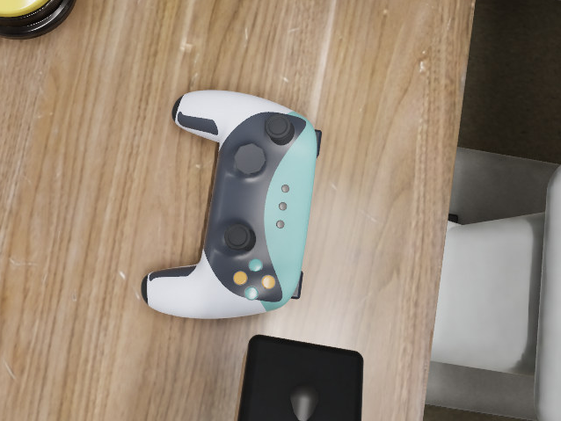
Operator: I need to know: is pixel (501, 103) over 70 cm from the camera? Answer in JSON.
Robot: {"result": true}
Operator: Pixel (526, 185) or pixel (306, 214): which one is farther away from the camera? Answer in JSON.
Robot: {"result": "pixel (526, 185)"}
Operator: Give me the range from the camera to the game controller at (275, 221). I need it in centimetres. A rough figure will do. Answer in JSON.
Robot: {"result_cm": 42}
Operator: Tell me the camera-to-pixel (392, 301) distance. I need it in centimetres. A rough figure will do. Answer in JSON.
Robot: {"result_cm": 47}
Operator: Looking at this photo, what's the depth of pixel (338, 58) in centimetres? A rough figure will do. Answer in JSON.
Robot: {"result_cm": 49}
